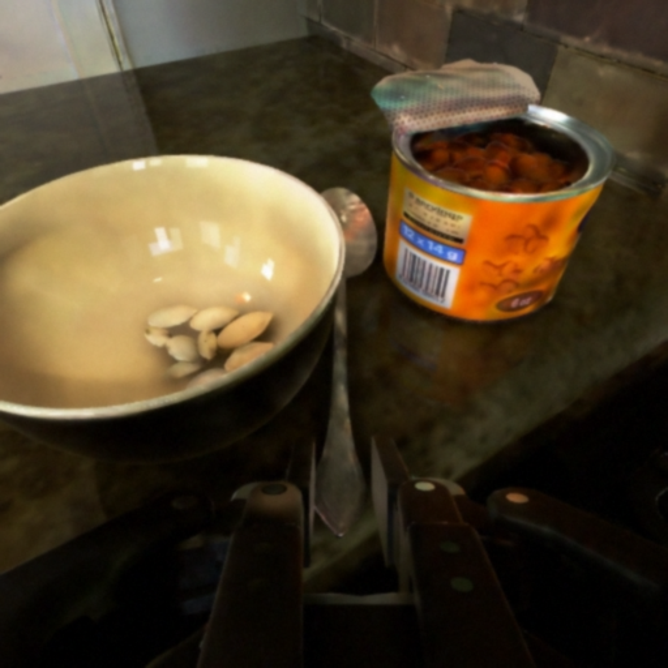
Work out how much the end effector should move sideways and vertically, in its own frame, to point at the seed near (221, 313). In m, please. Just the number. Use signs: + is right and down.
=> -0.048, -0.047
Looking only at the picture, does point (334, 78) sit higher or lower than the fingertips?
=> higher
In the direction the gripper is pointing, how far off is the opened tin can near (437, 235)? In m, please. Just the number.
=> 0.038
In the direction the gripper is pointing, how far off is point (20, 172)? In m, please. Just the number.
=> 0.164
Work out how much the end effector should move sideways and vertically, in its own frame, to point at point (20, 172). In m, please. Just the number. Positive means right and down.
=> -0.206, -0.130
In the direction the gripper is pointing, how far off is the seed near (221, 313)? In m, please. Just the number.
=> 0.041
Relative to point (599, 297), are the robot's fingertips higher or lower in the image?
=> lower
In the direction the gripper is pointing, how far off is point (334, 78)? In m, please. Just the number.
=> 0.286
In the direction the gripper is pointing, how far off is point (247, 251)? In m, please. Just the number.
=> 0.046
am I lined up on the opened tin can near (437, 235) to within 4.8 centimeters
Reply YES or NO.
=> NO
